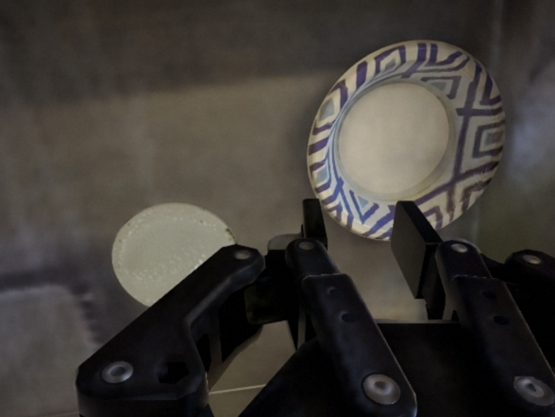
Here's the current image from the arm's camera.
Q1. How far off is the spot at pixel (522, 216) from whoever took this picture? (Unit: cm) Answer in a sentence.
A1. In this image, the depth of the spot at pixel (522, 216) is roughly 31.6cm.

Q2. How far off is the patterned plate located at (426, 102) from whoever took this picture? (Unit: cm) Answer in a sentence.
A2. In this image, the depth of the patterned plate located at (426, 102) is roughly 33.5cm.

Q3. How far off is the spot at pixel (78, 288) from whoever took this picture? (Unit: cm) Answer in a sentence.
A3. In this image, the depth of the spot at pixel (78, 288) is roughly 38.2cm.

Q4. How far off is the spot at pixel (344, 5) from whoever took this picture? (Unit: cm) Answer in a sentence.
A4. In this image, the depth of the spot at pixel (344, 5) is roughly 30.2cm.

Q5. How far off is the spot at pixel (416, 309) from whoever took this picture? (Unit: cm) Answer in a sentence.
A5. In this image, the depth of the spot at pixel (416, 309) is roughly 42.3cm.

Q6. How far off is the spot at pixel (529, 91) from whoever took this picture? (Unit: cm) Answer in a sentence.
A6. In this image, the depth of the spot at pixel (529, 91) is roughly 29.1cm.

